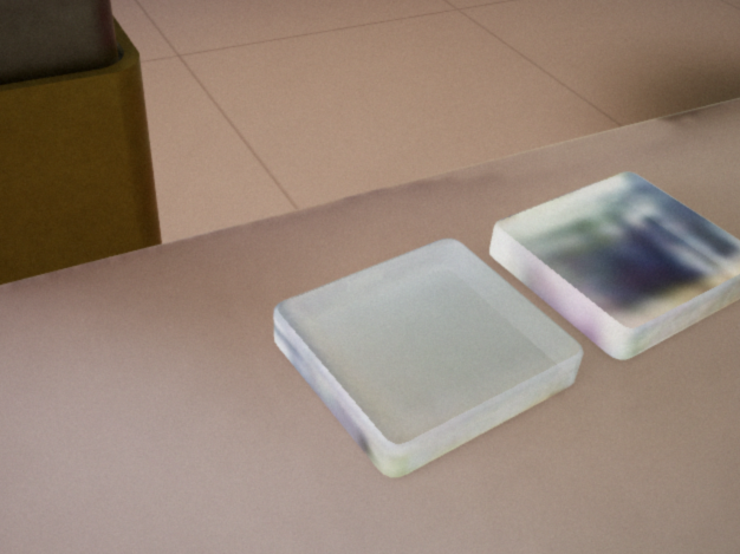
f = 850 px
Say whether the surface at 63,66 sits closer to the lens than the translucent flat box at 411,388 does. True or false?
false
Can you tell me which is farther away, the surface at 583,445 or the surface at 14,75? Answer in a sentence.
The surface at 14,75 is deeper.
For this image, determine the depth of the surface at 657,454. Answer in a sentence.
I'd estimate 0.249m.
